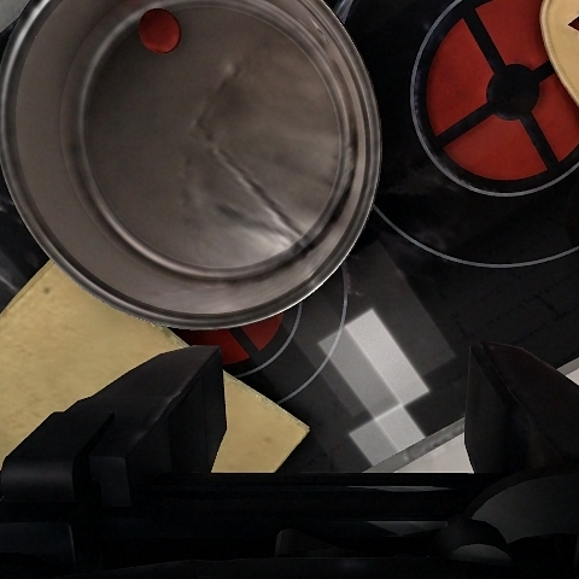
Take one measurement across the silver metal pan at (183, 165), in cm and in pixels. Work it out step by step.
True size ≈ 9.7 cm
Edge pixels: (0, 165), (381, 165)
Size in pixels = 381 - 0 = 381 px
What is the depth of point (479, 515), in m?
0.063
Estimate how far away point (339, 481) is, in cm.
8.1
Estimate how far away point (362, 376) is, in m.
0.190
